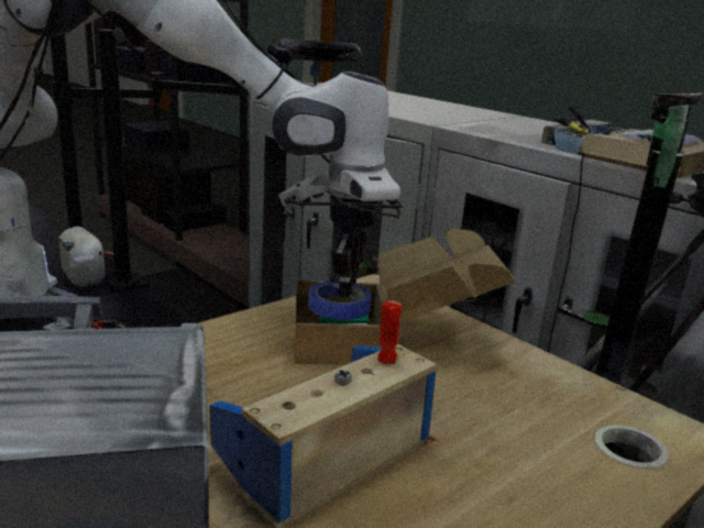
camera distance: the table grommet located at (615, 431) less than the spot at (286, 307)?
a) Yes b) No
a
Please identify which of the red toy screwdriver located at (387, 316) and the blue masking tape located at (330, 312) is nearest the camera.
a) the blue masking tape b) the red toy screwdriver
b
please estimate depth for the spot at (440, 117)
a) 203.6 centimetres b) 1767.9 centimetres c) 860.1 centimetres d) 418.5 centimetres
a
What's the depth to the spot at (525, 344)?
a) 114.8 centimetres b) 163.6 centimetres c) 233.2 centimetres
a
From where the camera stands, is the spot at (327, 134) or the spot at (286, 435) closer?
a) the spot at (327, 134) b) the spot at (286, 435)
b
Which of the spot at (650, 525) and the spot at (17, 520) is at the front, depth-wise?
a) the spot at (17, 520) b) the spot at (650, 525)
a
